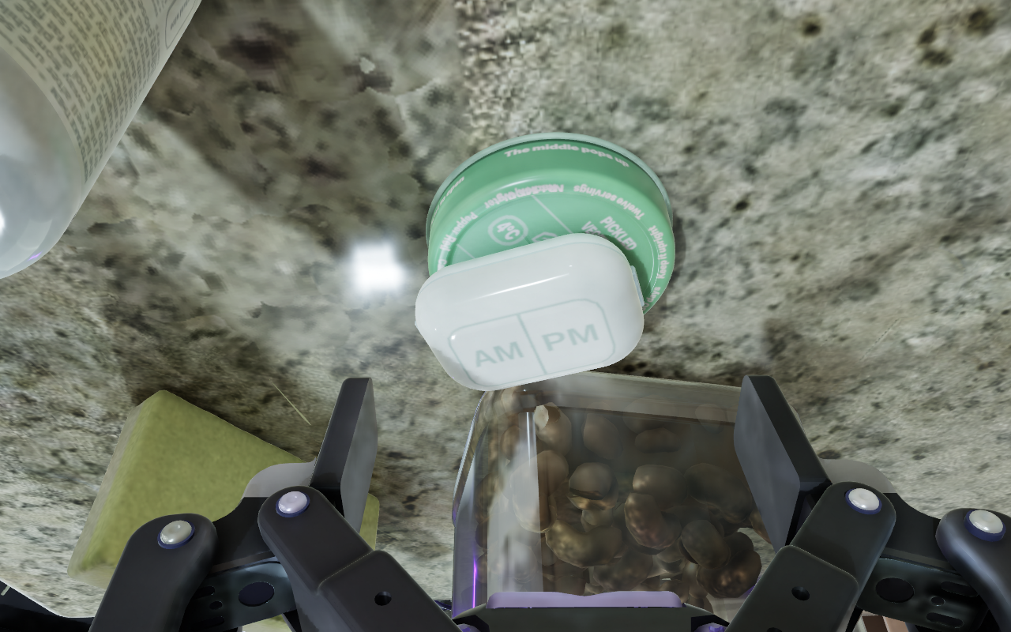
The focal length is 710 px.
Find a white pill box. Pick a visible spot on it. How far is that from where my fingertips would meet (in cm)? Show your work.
Where the fingertips would meet: pixel (555, 377), depth ~ 18.2 cm
White pill box: pixel (469, 314), depth ~ 18.5 cm
Forward = object depth - fingertip depth = 18.5 - 18.2 = 0.3 cm
Right of the fingertips ~ -2.2 cm
Down from the fingertips ~ -1.6 cm
Distance = sqrt(forward**2 + right**2 + down**2) = sqrt(0.3**2 + (-2.2)**2 + (-1.6)**2) = 2.7 cm
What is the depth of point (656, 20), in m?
0.17
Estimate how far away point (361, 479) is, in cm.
15.4
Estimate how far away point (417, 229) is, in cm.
21.3
